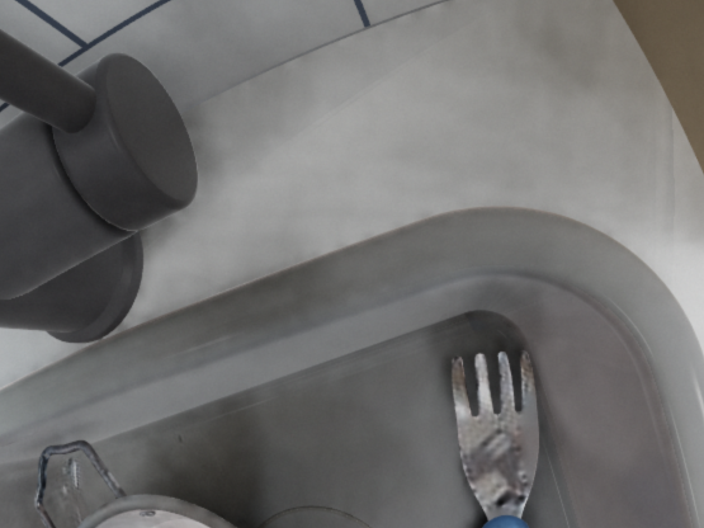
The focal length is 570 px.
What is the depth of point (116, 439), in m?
0.193
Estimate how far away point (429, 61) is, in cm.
11.2
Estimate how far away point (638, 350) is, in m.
0.098
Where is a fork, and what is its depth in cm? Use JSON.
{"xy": [506, 474], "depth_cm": 16.5}
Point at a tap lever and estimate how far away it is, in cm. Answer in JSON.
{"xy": [117, 174], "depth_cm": 7.2}
